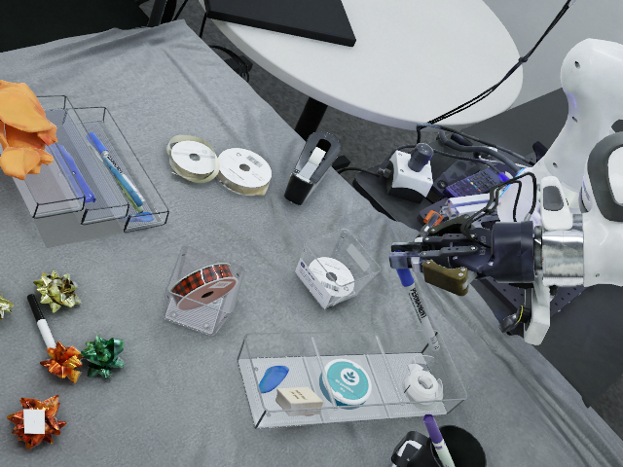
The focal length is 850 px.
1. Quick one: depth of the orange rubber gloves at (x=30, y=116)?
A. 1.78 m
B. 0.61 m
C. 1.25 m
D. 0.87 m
C
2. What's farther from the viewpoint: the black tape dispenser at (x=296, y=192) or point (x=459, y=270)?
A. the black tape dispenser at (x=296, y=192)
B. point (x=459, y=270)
A
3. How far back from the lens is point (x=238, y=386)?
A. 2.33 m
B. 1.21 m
B
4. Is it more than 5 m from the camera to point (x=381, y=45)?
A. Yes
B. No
B
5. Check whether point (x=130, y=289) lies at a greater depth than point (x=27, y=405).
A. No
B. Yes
B
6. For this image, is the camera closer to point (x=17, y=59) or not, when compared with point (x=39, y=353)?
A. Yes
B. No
B
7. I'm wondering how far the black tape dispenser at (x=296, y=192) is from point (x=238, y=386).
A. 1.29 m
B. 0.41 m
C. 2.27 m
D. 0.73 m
B
